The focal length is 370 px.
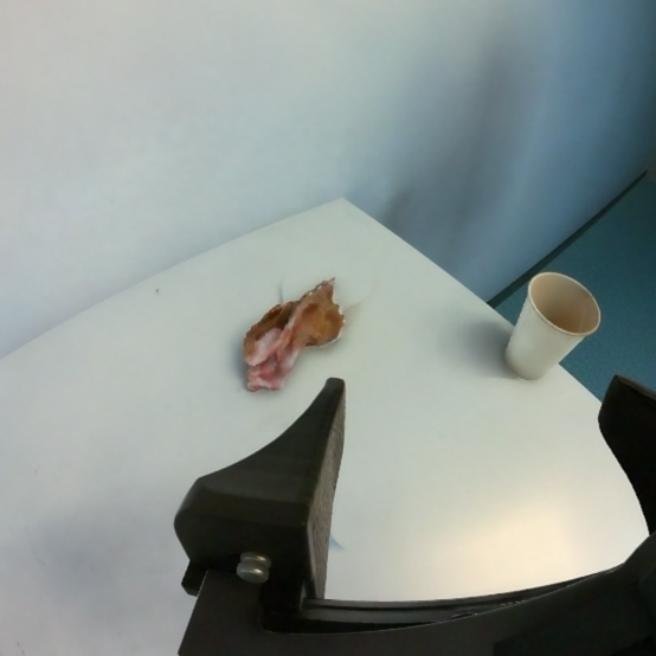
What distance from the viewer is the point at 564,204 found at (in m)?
1.222

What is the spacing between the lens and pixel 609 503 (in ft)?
0.756

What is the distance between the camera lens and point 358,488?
10.32 inches

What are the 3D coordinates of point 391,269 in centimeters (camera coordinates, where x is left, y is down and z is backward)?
(-7.4, -6.8, -41.8)

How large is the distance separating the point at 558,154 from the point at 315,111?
93.0 centimetres

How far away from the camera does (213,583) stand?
0.172ft

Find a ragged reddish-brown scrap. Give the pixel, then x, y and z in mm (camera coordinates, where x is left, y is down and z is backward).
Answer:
(322, 319), at (5, -8, -343)

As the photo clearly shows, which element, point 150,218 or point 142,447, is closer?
point 142,447

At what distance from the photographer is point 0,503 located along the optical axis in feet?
0.733

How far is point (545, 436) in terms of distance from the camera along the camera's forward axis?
0.280 m

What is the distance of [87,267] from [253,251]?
204 millimetres

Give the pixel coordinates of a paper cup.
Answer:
(550, 333)

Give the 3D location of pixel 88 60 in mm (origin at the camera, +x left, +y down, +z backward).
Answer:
(215, -228, -212)

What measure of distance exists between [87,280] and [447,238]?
2.363 ft

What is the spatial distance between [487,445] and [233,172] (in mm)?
388

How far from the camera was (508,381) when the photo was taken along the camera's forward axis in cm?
31.9

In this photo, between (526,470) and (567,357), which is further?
(567,357)

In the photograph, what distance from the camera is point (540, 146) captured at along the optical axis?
0.790 meters

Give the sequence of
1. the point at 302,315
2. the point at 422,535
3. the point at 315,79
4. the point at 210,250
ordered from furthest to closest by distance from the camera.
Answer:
the point at 210,250, the point at 315,79, the point at 302,315, the point at 422,535
